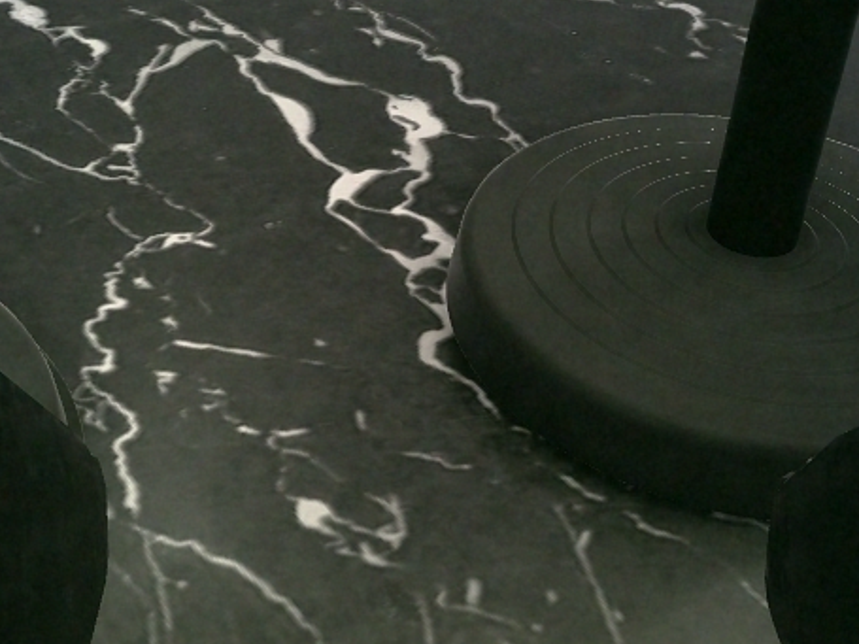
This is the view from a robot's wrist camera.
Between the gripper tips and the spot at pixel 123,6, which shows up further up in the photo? The spot at pixel 123,6
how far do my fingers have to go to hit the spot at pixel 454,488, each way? 0.009 meters to the right / 0.065 meters down / 0.094 meters forward
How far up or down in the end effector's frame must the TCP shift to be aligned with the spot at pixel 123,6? 0.021 meters down
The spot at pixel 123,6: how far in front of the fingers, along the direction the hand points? Roughly 0.266 meters
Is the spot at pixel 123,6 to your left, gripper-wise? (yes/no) Yes
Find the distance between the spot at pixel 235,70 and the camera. Roughly 0.325 meters
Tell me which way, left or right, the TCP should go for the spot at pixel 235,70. Left
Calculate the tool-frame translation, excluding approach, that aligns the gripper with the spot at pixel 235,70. 0.039 meters to the left / 0.030 meters down
